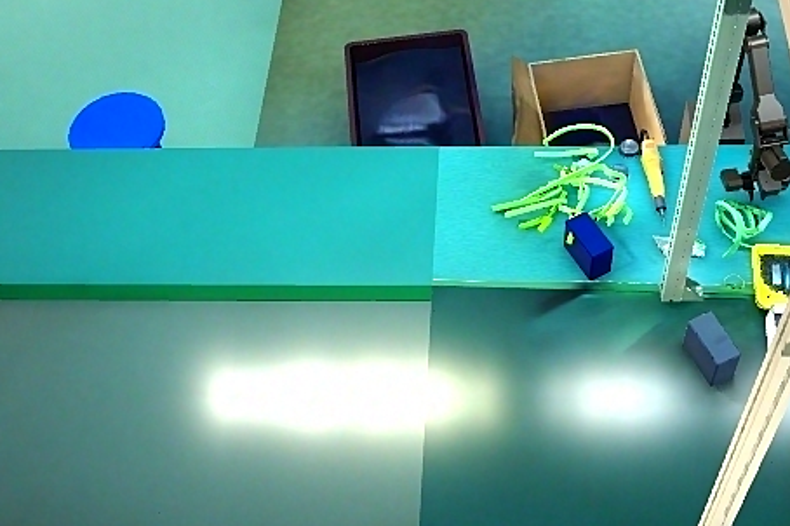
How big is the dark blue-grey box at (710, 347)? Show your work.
Actual size ≈ 15.9 cm
Opposite edges: (691, 318), (730, 377)
Size in the image = √((730 - 691)² + (377 - 318)²) = 71 px
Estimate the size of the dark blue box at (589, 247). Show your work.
Actual size ≈ 15.8 cm
Opposite edges: (568, 219), (607, 271)
Size in the image = √((607 - 568)² + (271 - 219)²) = 65 px
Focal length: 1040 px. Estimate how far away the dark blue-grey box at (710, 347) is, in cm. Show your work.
Distance = focal length · actual size / size in the image = 1040 · 15.9 / 71 = 232.9 cm
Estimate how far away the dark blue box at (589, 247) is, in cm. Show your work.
Distance = focal length · actual size / size in the image = 1040 · 15.8 / 65 = 252.8 cm
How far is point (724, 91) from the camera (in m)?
1.884
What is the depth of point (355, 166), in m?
2.781
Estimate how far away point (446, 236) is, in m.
2.628
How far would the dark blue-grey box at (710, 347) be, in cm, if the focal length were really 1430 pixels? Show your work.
Distance = focal length · actual size / size in the image = 1430 · 15.9 / 71 = 320.2 cm
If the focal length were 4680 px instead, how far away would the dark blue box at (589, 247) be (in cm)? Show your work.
Distance = focal length · actual size / size in the image = 4680 · 15.8 / 65 = 1137.6 cm
